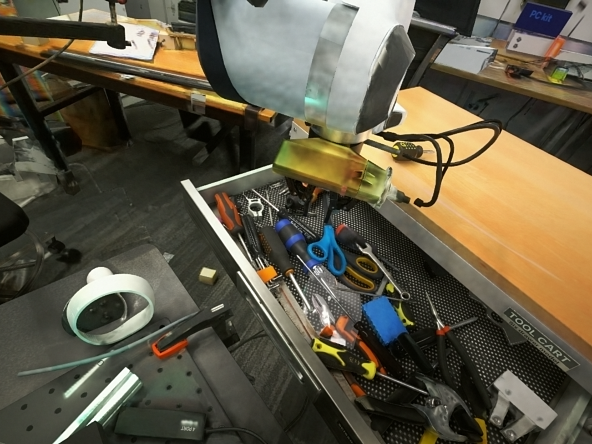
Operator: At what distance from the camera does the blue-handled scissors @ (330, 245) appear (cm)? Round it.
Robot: 55 cm
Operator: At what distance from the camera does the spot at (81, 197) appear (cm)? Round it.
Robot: 160 cm
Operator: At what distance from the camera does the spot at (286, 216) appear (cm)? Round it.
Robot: 59 cm
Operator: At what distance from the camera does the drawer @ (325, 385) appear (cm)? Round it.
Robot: 35 cm
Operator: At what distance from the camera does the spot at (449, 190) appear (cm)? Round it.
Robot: 54 cm
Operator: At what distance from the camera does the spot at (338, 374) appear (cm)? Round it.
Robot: 40 cm
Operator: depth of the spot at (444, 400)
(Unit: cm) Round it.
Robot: 38 cm
